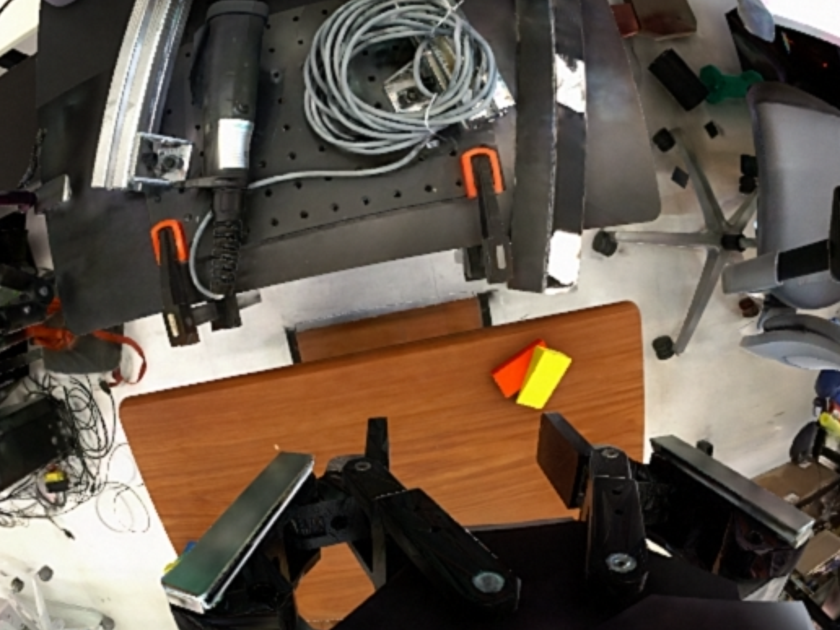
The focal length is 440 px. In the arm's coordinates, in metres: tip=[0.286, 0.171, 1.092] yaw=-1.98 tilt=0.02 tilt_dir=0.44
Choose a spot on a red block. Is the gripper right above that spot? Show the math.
Red block: pixel (515, 378)
Spot straight below the gripper: (401, 277)
Gap right in the picture ≈ 0.092 m
Gap up in the picture ≈ -0.049 m
Picture right, in the arm's axes = (cos(yaw), sin(yaw)) = (cos(-1.98), sin(-1.98)) = (-0.398, -0.917)
Picture up, in the arm's axes = (-sin(yaw), cos(yaw)) = (0.917, -0.398)
Move = gap right * picture right + gap up * picture up = 0.092 * (-0.398, -0.917) + (-0.049) * (0.917, -0.398) = (-0.082, -0.065) m
Target = tip + move = (0.286, 0.171) + (-0.082, -0.065) = (0.204, 0.106) m
Distance to move = sqrt((-0.082)^2 + (-0.065)^2) = 0.105 m
Lined up (within 0.02 m)? 0.105 >= 0.02, so no
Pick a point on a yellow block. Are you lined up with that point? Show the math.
Yellow block: pixel (534, 389)
Spot straight below the gripper: (401, 277)
Gap right in the picture ≈ 0.109 m
Gap up in the picture ≈ -0.058 m
Picture right, in the arm's axes = (cos(yaw), sin(yaw)) = (cos(-1.98), sin(-1.98)) = (-0.398, -0.917)
Picture up, in the arm's axes = (-sin(yaw), cos(yaw)) = (0.917, -0.398)
Move = gap right * picture right + gap up * picture up = 0.109 * (-0.398, -0.917) + (-0.058) * (0.917, -0.398) = (-0.097, -0.077) m
Target = tip + move = (0.286, 0.171) + (-0.097, -0.077) = (0.189, 0.094) m
Distance to move = sqrt((-0.097)^2 + (-0.077)^2) = 0.124 m
Lined up (within 0.02 m)? 0.124 >= 0.02, so no
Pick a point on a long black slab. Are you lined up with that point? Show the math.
Long black slab: pixel (560, 160)
Spot straight below the gripper: (401, 277)
Gap right in the picture ≈ 0.112 m
Gap up in the picture ≈ 0.150 m
Picture right, in the arm's axes = (cos(yaw), sin(yaw)) = (cos(-1.98), sin(-1.98)) = (-0.398, -0.917)
Picture up, in the arm's axes = (-sin(yaw), cos(yaw)) = (0.917, -0.398)
Move = gap right * picture right + gap up * picture up = 0.112 * (-0.398, -0.917) + 0.150 * (0.917, -0.398) = (0.093, -0.162) m
Target = tip + move = (0.286, 0.171) + (0.093, -0.162) = (0.379, 0.009) m
Distance to move = sqrt(0.093^2 + (-0.162)^2) = 0.187 m
Lined up (within 0.02 m)? 0.187 >= 0.02, so no
